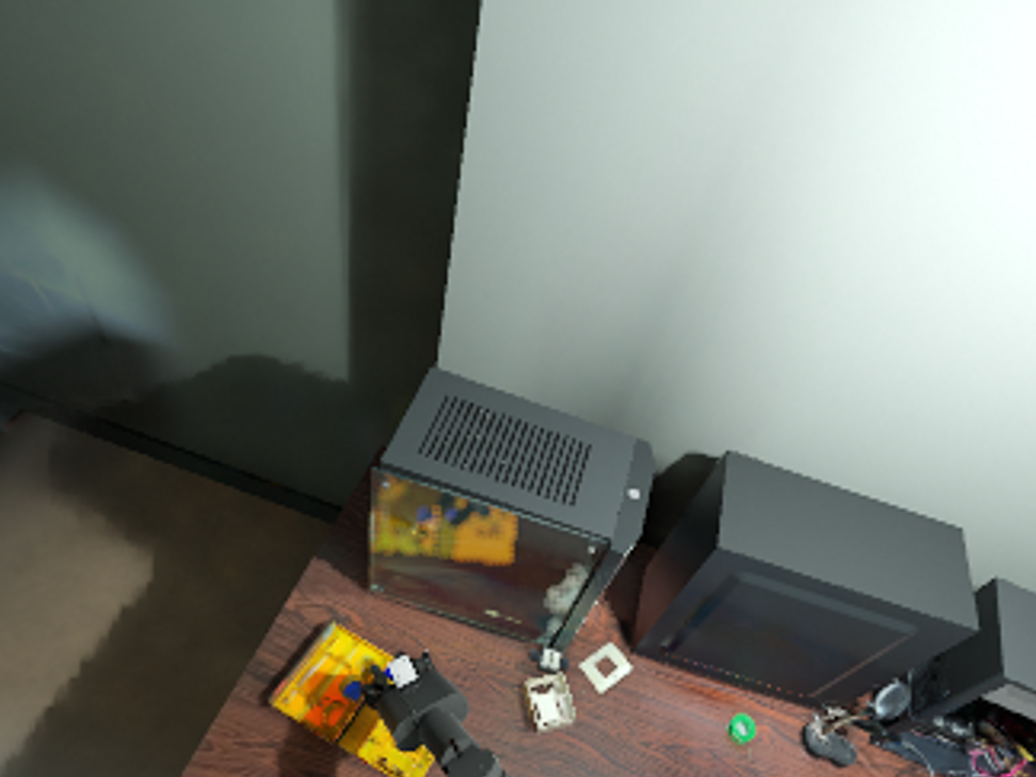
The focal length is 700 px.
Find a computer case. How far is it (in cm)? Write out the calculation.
Position in the image: (471, 500)
Edges: (371, 467), (626, 556)
Span in pixels = √((626 − 371)² + (556 − 467)²) = 270 px
Real span ≈ 35.5 cm
Depth = focal length × real span ÷ span in pixels = 700 × 35.5 ÷ 270 = 92.0 cm
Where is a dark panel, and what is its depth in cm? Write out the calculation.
Position in the image: (800, 599)
Edges: (662, 544), (955, 642)
Span in pixels = √((955 − 662)² + (642 − 544)²) = 309 px
Real span ≈ 47.4 cm
Depth = focal length × real span ÷ span in pixels = 700 × 47.4 ÷ 309 = 107.4 cm
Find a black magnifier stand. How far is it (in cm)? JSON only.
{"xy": [896, 695], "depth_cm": 107.7}
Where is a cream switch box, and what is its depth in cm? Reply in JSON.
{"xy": [548, 698], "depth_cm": 117.4}
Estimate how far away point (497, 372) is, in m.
1.160
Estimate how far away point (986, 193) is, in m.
0.759
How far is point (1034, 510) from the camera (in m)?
1.089
